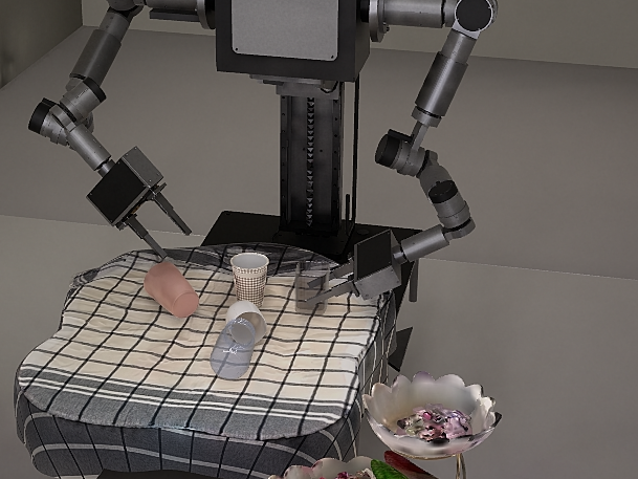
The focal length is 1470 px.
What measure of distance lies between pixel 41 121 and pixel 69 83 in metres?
0.104

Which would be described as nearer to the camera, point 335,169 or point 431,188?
point 431,188

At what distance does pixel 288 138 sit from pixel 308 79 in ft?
1.172

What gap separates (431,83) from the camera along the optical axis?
9.490 feet

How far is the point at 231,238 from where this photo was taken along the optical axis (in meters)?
3.471

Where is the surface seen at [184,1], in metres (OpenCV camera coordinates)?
(-0.274, -0.485, 3.005)

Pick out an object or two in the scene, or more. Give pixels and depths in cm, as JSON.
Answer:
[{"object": "tiered serving stand", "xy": [440, 411], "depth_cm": 219.4}, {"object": "checked paper cup", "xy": [244, 263], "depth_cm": 283.1}, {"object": "pink plastic cup", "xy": [167, 278], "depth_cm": 278.7}, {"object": "clear plastic bottle", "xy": [229, 350], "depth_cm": 254.9}, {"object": "clear cup", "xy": [313, 286], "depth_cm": 276.3}]

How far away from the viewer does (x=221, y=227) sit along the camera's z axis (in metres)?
3.522

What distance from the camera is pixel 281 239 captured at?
3.435m

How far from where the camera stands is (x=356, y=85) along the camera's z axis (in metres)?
3.308

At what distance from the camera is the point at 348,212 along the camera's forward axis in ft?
10.992

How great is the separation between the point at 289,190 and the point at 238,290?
63.2cm

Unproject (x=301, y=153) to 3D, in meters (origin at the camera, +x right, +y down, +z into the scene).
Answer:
(-0.041, -0.196, 3.361)

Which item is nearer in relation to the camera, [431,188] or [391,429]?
[391,429]

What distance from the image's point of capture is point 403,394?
224.3 cm

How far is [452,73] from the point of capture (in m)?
2.877

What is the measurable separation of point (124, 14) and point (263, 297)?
709 mm

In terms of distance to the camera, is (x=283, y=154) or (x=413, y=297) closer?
(x=283, y=154)
